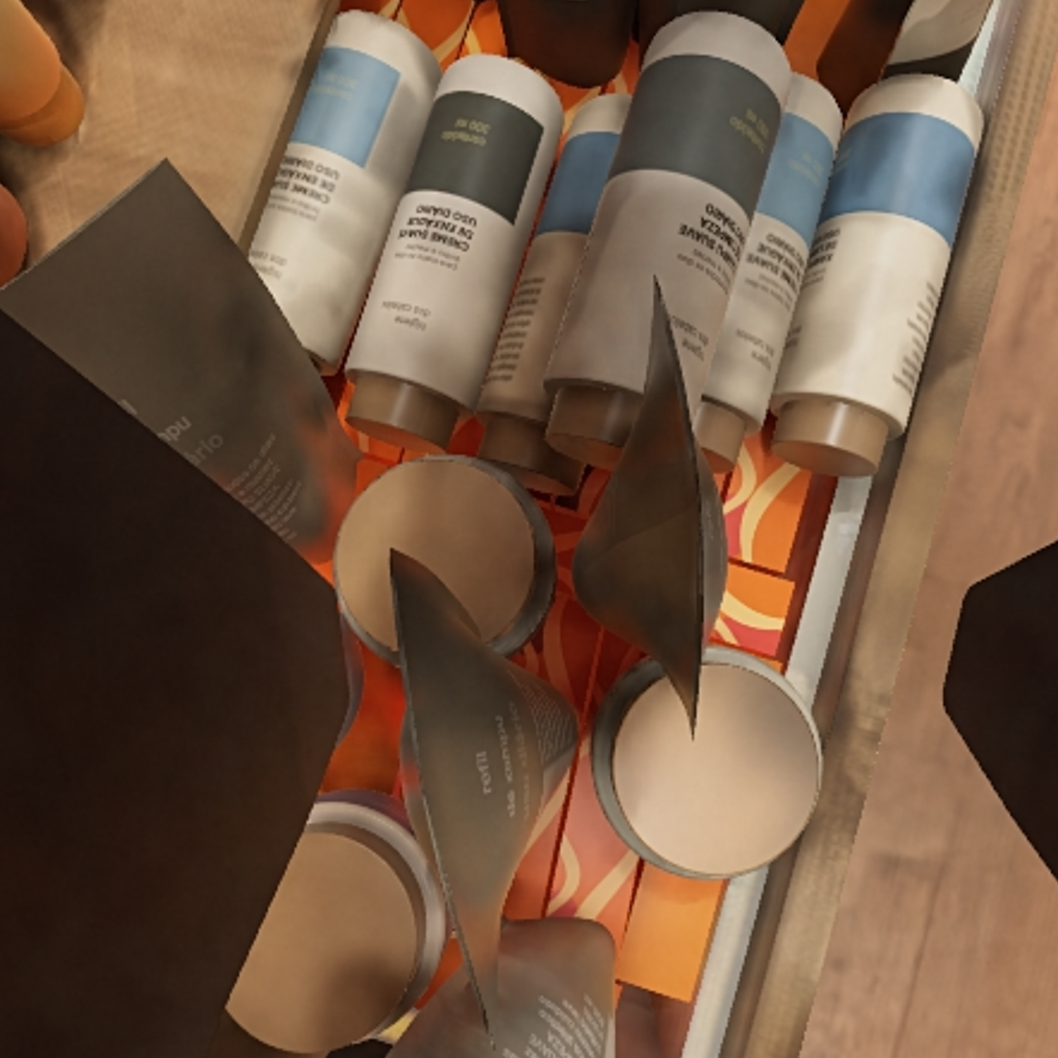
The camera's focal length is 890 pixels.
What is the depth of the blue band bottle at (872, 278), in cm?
38.2
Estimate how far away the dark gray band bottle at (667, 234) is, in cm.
32.8
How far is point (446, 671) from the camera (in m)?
0.22
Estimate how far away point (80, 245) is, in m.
0.20
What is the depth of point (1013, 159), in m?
0.39
